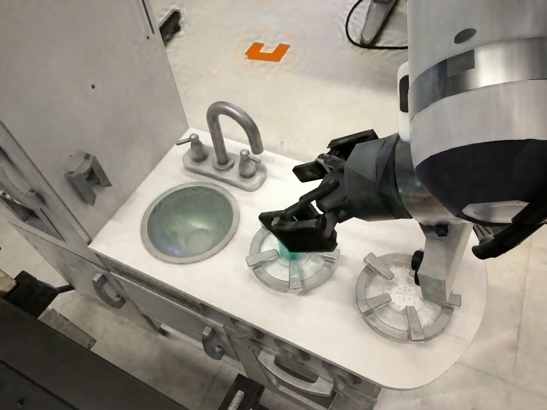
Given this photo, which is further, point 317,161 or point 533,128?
point 317,161

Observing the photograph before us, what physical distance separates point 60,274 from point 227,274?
0.574 meters

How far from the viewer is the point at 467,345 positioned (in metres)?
0.563

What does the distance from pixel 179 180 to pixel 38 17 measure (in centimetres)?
33.7

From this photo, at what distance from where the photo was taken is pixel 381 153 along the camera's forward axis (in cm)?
35.8

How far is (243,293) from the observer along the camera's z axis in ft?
2.078

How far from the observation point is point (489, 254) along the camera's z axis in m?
0.222

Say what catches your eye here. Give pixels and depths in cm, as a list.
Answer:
- faucet handle (248, 168): 73.2 cm
- stove knob (337, 375): 58.6 cm
- sink bowl (181, 216): 78.4 cm
- toy cabinet door (36, 217): 79.6 cm

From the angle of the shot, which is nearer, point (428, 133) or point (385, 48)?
point (428, 133)

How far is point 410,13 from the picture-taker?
0.246 meters

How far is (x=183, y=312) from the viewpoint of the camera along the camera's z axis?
0.751 meters

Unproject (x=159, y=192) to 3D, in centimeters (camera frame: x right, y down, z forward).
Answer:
(-19.9, -2.1, 76.4)

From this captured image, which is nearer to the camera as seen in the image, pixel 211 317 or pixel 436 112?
pixel 436 112

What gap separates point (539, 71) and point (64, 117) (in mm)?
565

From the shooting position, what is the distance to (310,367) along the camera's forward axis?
65.2 cm

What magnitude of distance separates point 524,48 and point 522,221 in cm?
7.5

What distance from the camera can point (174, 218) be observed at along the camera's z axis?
0.778 metres

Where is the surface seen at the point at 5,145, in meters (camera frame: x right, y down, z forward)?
(-0.330, -0.073, 0.538)
